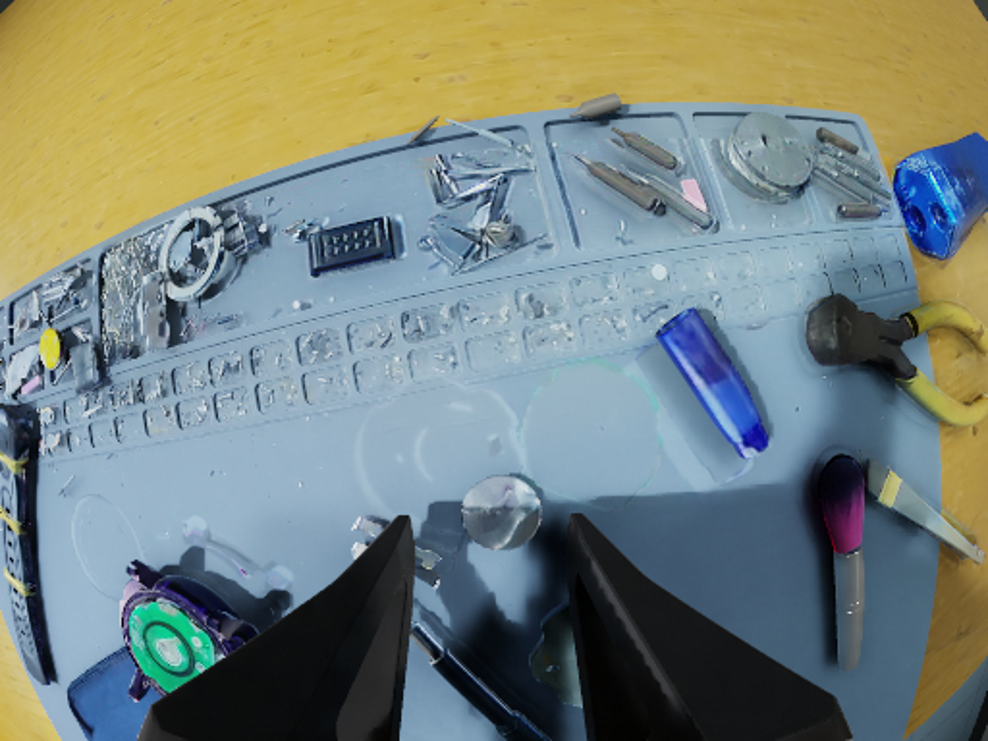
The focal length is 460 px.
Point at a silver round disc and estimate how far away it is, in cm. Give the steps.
Pixel: (496, 521)
Endpoints: (461, 513), (539, 513)
Span in pixels = 539 - 461 = 78 px
Real span ~ 2.0 cm
Depth = focal length * real span / span in pixels = 460 * 2.0 / 78 = 11.8 cm
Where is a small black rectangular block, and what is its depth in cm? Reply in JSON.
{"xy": [329, 251], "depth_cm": 11.3}
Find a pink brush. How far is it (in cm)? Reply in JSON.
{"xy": [842, 485], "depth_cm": 10.3}
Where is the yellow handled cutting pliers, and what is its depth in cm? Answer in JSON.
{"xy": [828, 340], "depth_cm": 10.7}
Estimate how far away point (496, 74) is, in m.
0.12
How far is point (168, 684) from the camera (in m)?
0.09
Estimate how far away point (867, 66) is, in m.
0.12
